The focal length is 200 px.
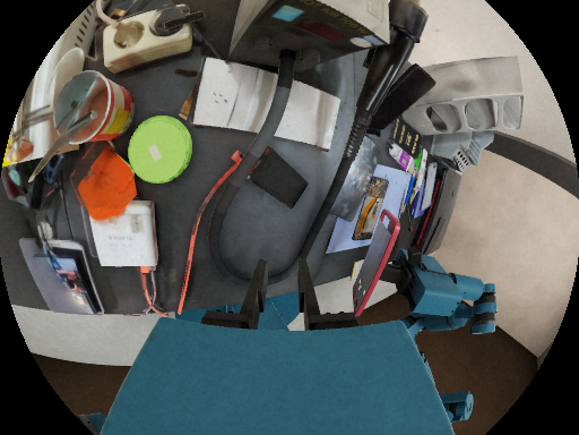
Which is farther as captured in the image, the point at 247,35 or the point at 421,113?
the point at 421,113

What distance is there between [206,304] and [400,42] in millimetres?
464

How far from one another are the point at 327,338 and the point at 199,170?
9.37 inches

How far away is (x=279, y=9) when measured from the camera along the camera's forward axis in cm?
9.1

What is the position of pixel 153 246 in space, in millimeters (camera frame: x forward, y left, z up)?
(217, 176, -37)

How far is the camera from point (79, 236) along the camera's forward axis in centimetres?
17.5

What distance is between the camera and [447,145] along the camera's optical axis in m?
0.432

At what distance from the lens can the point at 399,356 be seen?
0.067 meters

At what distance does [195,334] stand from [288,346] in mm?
46

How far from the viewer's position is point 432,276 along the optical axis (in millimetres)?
257

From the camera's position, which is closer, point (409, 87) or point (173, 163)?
point (173, 163)

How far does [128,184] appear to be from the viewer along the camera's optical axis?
17.4 cm

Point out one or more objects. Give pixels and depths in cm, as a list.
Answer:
- light blue rectangular sheet (386, 172): 40.1 cm
- black pouch (279, 171): 28.2 cm

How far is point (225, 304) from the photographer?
0.344 m

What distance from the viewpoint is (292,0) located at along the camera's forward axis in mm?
79

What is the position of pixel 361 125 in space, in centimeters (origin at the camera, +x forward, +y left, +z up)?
(20.1, -8.1, 10.4)

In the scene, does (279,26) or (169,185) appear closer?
(279,26)

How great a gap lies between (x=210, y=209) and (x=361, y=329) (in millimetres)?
242
